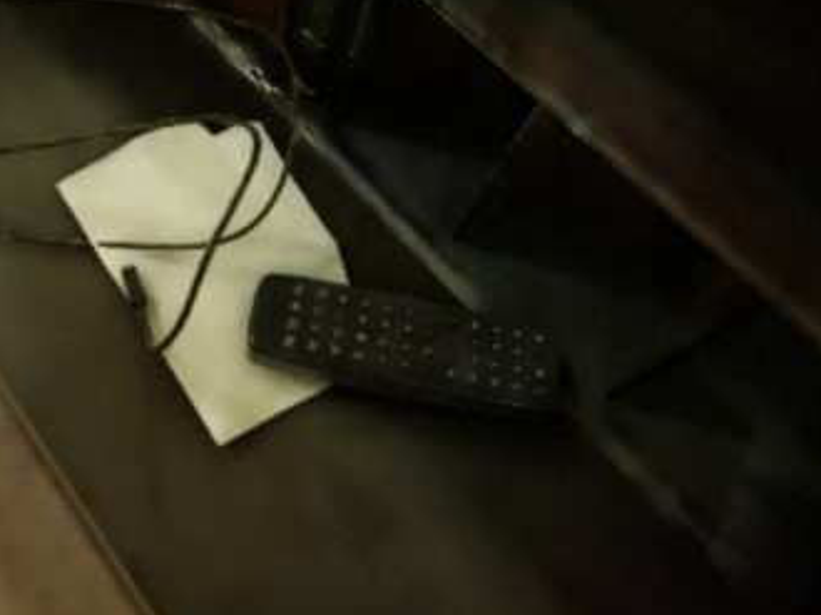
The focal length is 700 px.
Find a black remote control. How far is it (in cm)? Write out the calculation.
Position in the image: (404, 347)
Opposite edges: (249, 316), (559, 377)
Apparent size = √((559 − 249)² + (377 − 316)²) = 316 px
True size ≈ 16.1 cm
Distance = focal length × true size / apparent size = 700 × 16.1 / 316 = 35.7 cm
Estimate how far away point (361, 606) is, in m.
0.313
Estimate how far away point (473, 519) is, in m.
0.341
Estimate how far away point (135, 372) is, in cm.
35.2
